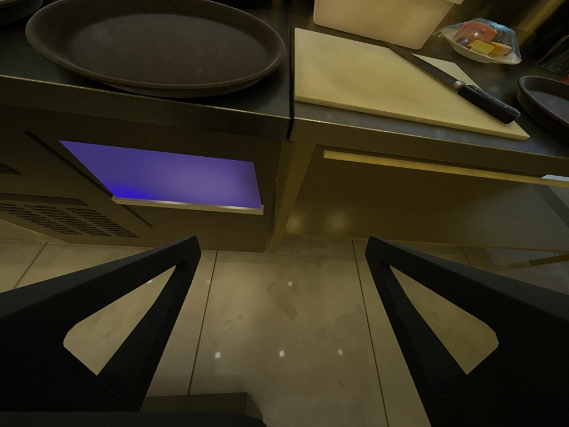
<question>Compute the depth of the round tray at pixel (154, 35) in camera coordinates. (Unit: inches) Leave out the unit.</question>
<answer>11.5</answer>
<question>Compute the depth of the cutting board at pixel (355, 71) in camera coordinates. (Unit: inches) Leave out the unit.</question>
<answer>13.2</answer>
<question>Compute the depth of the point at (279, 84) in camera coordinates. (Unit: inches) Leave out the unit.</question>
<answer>11.2</answer>
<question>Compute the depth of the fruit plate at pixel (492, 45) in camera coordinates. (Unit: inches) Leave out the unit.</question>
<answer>18.5</answer>
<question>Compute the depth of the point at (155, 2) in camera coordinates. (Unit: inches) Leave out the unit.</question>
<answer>13.1</answer>
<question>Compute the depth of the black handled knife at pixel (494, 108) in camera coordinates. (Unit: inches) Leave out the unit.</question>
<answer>12.4</answer>
